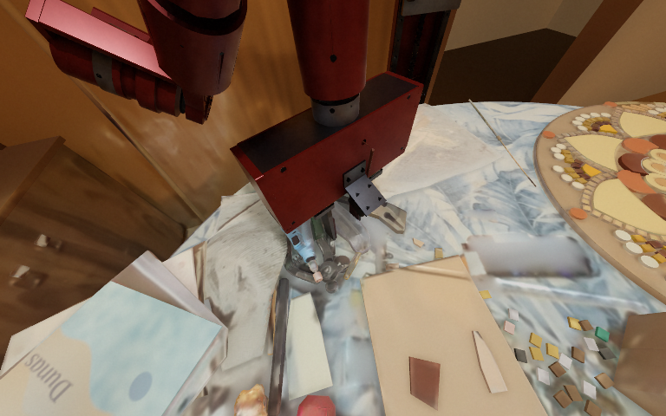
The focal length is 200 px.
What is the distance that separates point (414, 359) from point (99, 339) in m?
0.32

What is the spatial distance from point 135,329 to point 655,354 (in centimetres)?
49.2

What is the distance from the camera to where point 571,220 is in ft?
0.92

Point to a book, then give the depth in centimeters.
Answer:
(149,273), 24.5 centimeters

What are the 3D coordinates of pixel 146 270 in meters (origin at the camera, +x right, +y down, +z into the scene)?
(-0.230, 0.078, 0.247)

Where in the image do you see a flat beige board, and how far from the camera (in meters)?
(436, 319), 0.228 meters

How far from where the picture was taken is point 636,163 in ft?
1.04

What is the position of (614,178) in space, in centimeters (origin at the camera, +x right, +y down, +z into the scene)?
(43.7, -4.5, 31.1)

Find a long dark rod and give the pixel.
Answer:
(277, 352)

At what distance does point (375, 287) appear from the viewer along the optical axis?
25.2 centimetres

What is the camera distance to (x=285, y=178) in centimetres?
13.7

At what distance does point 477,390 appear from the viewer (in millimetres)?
192

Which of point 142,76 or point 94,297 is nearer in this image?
point 142,76

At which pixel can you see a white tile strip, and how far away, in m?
[305,336], 0.229 m

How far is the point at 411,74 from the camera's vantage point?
635 millimetres

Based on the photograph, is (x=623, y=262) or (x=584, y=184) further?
(x=584, y=184)

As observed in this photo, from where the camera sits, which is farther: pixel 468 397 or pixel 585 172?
pixel 585 172

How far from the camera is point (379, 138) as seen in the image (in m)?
0.18

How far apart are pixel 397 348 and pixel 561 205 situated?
1.034ft

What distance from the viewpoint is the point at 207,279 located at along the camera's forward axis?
0.26 meters

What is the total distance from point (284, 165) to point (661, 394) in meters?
0.34
